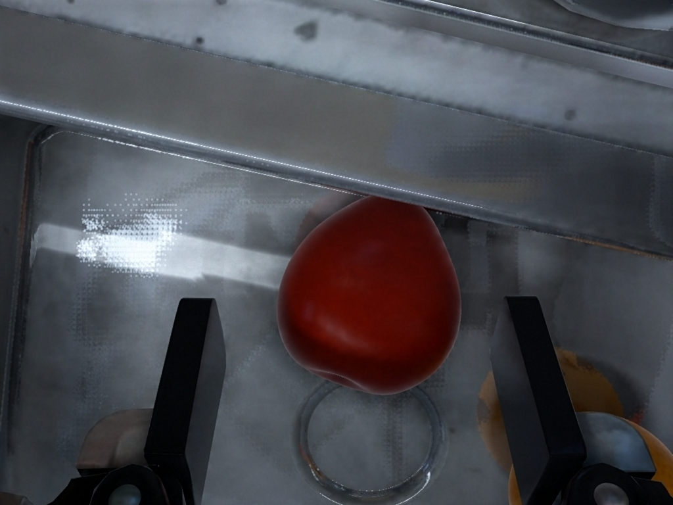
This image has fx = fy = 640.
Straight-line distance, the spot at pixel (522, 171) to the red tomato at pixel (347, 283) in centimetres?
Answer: It comes to 4.8 cm.
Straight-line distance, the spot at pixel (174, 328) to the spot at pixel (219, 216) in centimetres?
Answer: It comes to 5.1 cm.
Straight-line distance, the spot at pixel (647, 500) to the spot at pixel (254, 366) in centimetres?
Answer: It comes to 10.8 cm.
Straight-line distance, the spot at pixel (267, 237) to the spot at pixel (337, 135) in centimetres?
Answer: It comes to 7.7 cm.
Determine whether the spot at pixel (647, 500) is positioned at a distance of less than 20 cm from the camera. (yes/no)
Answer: yes
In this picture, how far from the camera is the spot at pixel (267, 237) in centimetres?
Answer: The camera is 16.8 cm from the spot at pixel (267, 237).
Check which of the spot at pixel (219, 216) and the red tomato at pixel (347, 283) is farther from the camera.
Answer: I think the spot at pixel (219, 216).
